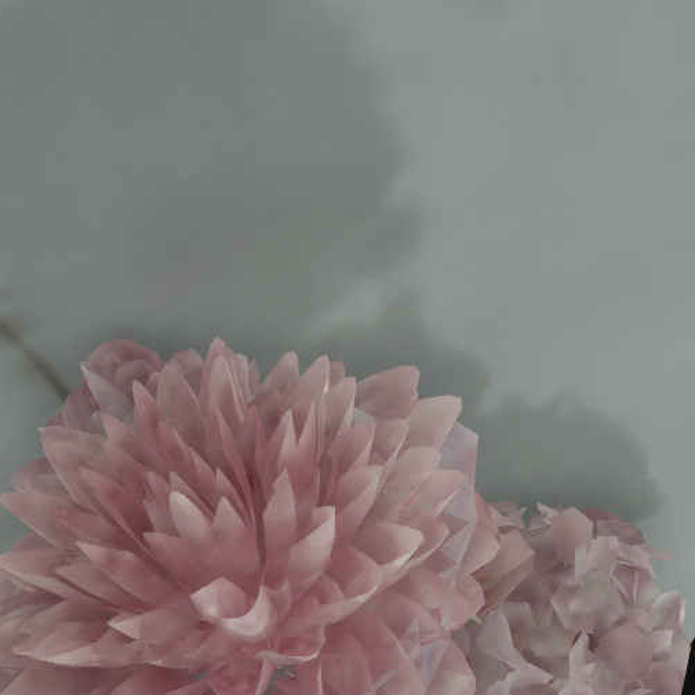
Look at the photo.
<question>If I'm looking through this camera, how far away is the pink artificial flower bouquet at pixel <237, 679>? In millimeters, please.</question>
<answer>About 120 millimeters</answer>
<question>Distance from camera: which is greater, pixel <561, 648> or pixel <193, 400>?</question>
<answer>Pixel <561, 648></answer>
<question>What's the distance from my viewpoint to pixel <200, 437>? In millimeters, please.</question>
<answer>About 137 millimeters</answer>
